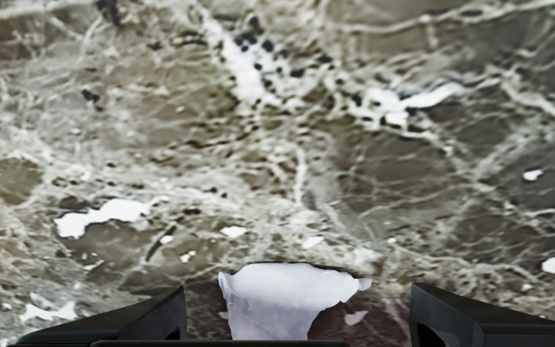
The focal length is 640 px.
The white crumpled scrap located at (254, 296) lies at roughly 8 in from the camera.
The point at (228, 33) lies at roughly 7 in from the camera.
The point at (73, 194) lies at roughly 8 in from the camera.
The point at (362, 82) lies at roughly 7 in from the camera.
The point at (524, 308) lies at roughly 9 in from the camera.
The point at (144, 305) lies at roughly 7 in from the camera.
